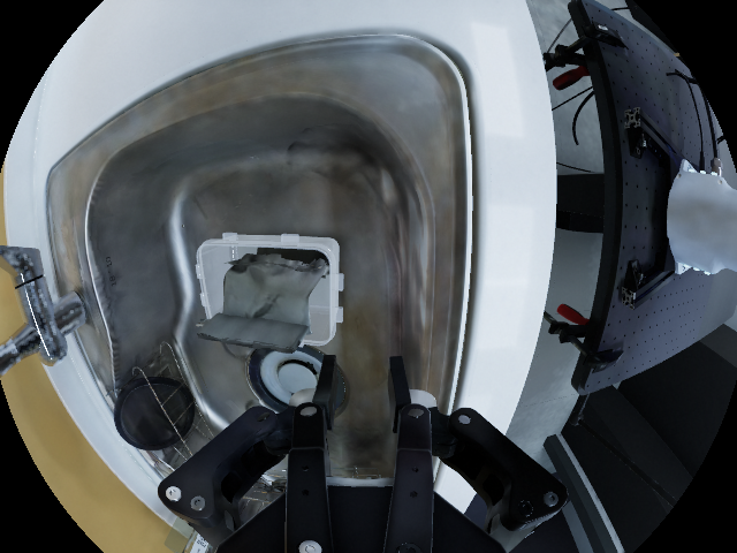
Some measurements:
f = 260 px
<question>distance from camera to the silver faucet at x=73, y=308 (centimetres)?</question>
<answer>17.0 cm, roughly.</answer>
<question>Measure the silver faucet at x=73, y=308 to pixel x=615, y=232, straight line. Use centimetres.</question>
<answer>Roughly 71.3 cm.</answer>
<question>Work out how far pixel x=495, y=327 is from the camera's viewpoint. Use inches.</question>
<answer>About 6.2 in from the camera.</answer>
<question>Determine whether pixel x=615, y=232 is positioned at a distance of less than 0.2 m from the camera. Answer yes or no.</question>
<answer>no</answer>
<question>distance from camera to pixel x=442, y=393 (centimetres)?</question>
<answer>Roughly 18.7 cm.</answer>
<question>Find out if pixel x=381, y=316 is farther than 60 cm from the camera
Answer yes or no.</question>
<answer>no</answer>
